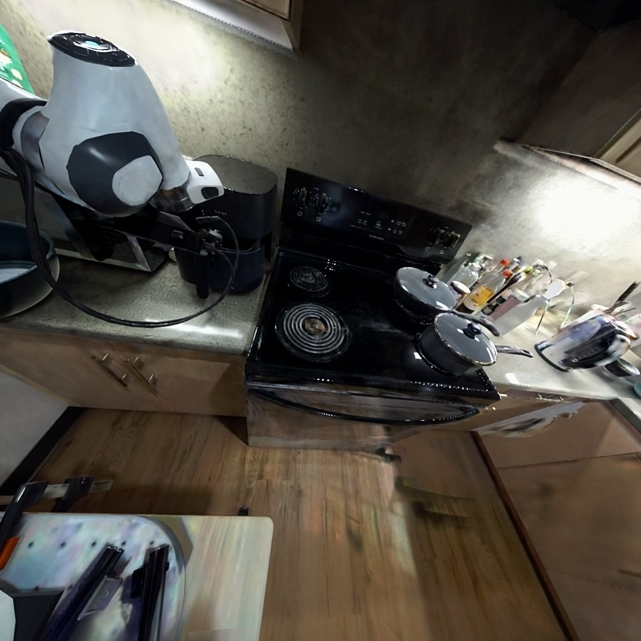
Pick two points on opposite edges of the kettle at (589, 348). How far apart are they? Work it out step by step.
Physical size ~ 17.9 cm
Endpoints: (578, 323), (597, 365)
Apparent size = sqrt((597 - 578)**2 + (365 - 323)**2) = 46 px
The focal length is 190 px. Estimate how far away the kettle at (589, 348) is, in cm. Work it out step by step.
Distance = focal length * physical size / apparent size = 190 * 17.9 / 46 = 73.9 cm
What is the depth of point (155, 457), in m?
0.98
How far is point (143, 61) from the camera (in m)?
0.54
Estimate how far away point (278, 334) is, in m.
0.54
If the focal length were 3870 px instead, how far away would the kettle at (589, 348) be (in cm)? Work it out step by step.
Distance = focal length * physical size / apparent size = 3870 * 17.9 / 46 = 1505.9 cm
